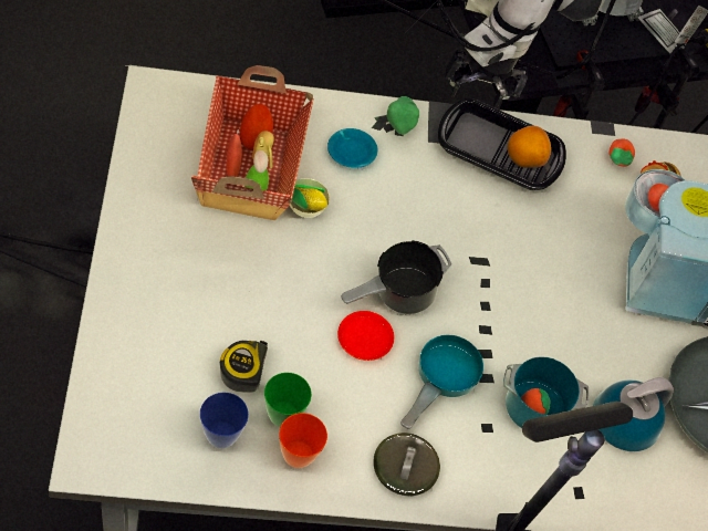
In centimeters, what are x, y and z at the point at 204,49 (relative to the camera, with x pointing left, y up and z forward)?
(43.1, 62.3, 348.9)

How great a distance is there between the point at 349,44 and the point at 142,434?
6.136 feet

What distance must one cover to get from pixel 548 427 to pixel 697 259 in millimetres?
612

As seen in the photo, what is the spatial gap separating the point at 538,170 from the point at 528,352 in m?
0.42

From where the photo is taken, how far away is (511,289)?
2250 mm

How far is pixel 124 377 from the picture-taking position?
2.04 metres

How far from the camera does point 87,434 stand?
1.98m

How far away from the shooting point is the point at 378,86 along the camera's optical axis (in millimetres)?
3504

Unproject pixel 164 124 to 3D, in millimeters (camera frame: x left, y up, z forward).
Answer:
(367, 273, 2347)

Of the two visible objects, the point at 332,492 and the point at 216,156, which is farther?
the point at 216,156

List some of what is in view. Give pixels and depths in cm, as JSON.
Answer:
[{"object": "small teal saucepan", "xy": [453, 358], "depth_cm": 214.6}, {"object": "light blue kitchen appliance", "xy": [682, 288], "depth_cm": 215.6}, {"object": "orange cup", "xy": [301, 431], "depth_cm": 200.2}, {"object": "green cup", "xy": [291, 389], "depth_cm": 203.2}, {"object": "dark pot lid", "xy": [401, 461], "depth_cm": 201.5}, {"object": "tape measure", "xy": [236, 375], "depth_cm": 202.2}]

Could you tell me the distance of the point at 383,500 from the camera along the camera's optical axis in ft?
6.51

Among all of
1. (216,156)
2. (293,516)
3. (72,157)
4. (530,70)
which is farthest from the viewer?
(72,157)

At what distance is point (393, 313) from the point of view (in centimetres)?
218.4

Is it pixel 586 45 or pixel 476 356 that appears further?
pixel 586 45

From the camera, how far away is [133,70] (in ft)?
7.91

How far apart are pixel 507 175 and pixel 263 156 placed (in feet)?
1.61

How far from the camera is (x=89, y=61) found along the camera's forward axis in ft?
11.17
